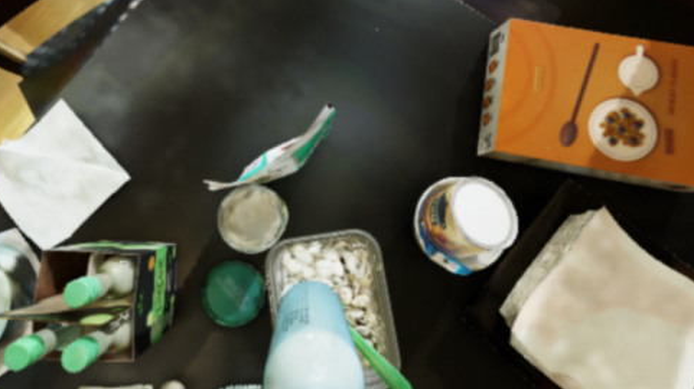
1. I'm trying to tell which is farther from the camera, the bottle at (x=323, y=386) or the white paper napkin at (x=59, y=151).
The white paper napkin.
2. how far is it the white paper napkin at (x=59, y=151) to the clear plastic box at (x=390, y=342)
Give it in inches. A rough figure will do.
21in.
3. Planning a pinch grasp on the white paper napkin at (x=59, y=151): how wide is it (inches)? A rough figure will do.
6in.
